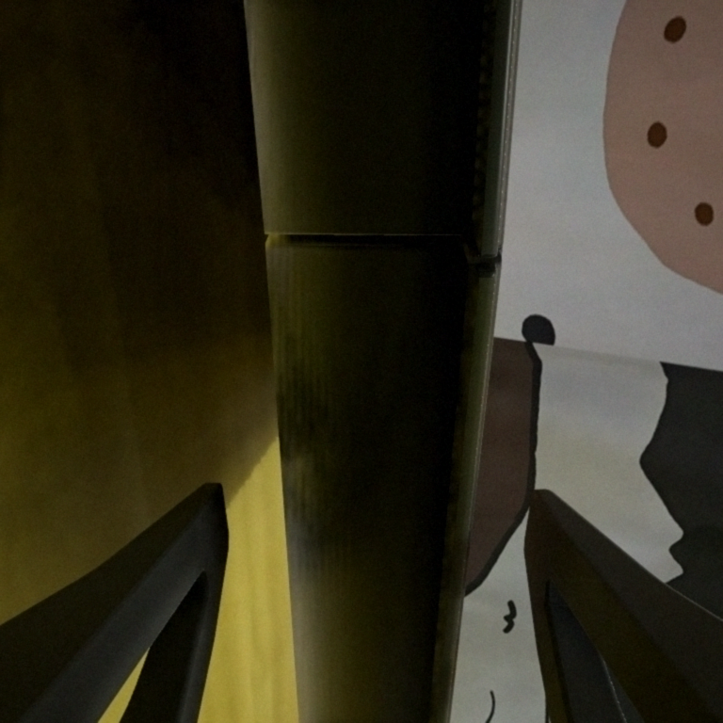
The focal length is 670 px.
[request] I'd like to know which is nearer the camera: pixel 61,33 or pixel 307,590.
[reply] Pixel 307,590 is closest.
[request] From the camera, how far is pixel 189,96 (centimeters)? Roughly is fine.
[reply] That's 22 cm.
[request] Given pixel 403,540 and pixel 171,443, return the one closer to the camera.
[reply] That would be pixel 403,540.
